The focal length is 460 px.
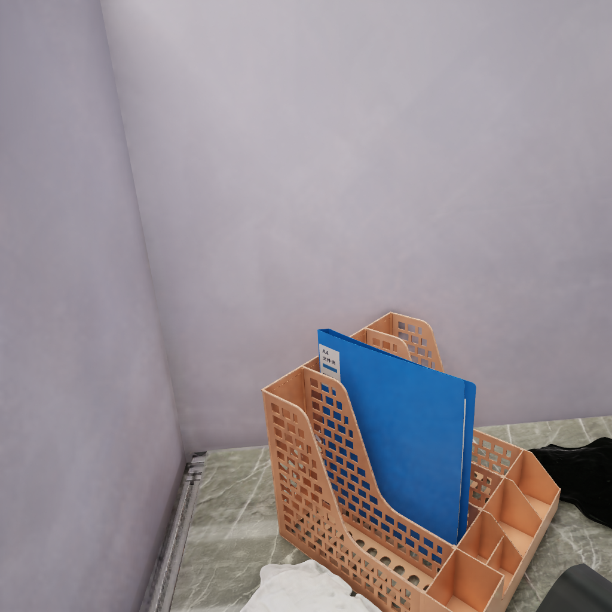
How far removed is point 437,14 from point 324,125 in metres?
0.229

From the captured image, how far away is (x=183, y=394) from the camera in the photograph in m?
0.911

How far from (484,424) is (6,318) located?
34.38 inches

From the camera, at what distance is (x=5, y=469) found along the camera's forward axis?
15.71 inches

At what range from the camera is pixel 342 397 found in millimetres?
654

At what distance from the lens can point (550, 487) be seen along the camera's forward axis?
749 mm

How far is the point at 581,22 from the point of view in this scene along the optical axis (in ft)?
2.304

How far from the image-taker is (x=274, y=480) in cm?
70.0

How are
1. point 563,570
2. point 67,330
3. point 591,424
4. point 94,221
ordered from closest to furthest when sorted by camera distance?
point 67,330 → point 94,221 → point 563,570 → point 591,424

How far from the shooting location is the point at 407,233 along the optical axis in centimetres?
81.2

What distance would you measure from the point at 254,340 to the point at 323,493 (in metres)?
0.337

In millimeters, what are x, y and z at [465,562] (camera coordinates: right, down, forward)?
(206, 330, 596)

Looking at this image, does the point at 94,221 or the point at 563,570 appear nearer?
the point at 94,221

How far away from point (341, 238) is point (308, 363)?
0.787 feet

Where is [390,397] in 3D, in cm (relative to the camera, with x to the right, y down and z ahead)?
(11.4, 12.4, 62.6)

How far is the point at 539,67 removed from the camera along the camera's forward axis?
72.3 centimetres

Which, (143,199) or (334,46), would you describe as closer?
(334,46)
